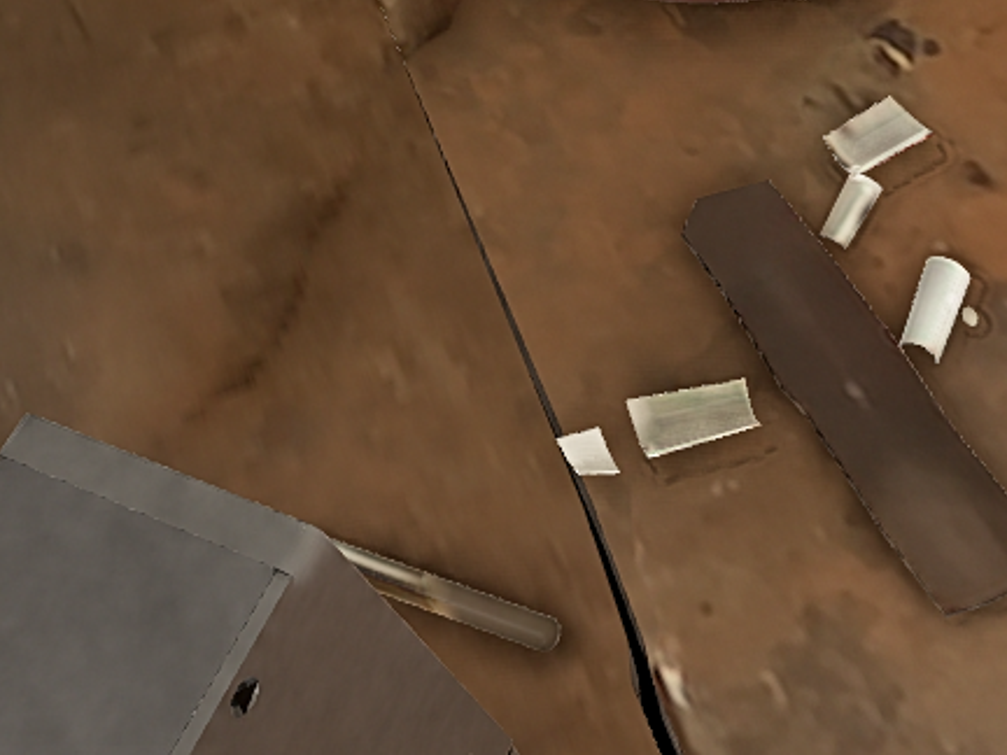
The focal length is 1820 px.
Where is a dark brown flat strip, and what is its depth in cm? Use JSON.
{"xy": [924, 448], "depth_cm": 40.8}
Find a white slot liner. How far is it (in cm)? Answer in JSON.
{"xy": [844, 227], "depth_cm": 43.6}
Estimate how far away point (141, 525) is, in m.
0.20
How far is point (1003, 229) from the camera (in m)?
0.44
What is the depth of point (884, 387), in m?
0.42
